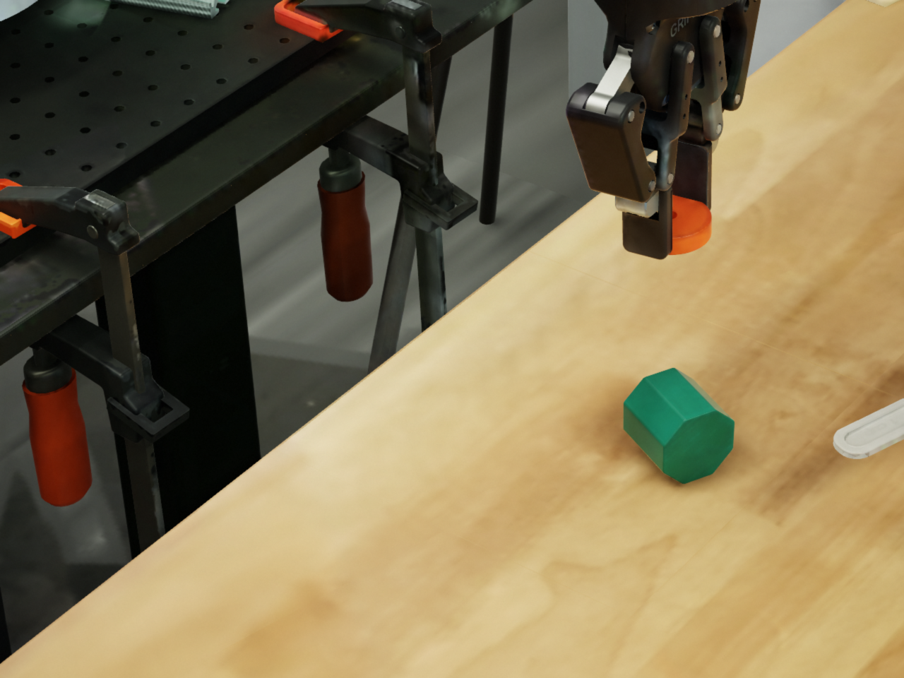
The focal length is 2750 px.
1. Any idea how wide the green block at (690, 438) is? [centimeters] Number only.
5
